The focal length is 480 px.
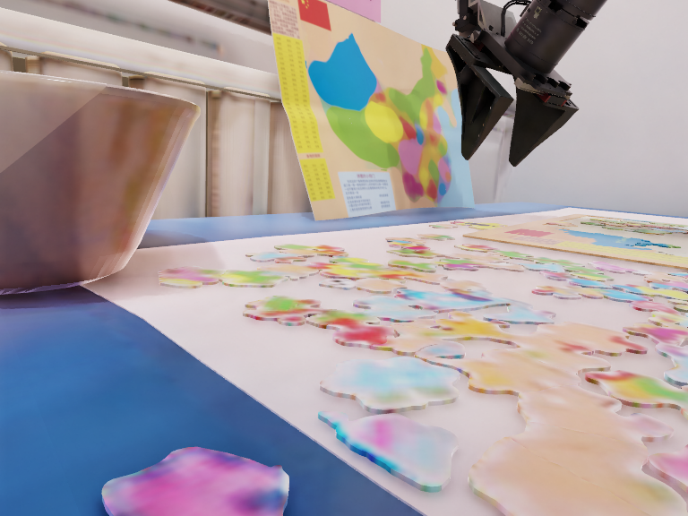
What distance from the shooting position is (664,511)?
8.4cm

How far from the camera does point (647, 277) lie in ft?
0.96

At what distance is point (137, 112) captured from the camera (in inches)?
6.73

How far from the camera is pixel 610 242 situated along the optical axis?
0.44 meters

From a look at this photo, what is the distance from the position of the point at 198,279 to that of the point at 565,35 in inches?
16.53

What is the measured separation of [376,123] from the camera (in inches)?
24.05

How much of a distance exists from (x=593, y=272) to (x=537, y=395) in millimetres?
201

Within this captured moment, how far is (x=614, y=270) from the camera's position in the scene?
306 millimetres

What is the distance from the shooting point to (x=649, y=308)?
21.9cm

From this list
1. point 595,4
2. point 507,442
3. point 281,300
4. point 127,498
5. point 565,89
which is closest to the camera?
point 127,498

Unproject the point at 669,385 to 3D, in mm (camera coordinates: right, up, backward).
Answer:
(93, -36, -136)

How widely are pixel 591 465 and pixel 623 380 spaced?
0.05 meters

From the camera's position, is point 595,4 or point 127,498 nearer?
point 127,498

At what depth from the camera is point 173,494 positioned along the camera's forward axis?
0.264 feet

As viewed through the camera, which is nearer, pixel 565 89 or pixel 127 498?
pixel 127 498

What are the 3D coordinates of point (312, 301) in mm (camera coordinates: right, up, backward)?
(-13, -18, -198)

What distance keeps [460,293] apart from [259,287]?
0.309 feet

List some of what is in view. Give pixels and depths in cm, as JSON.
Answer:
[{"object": "map reference poster", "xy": [395, 124], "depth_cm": 64.4}]
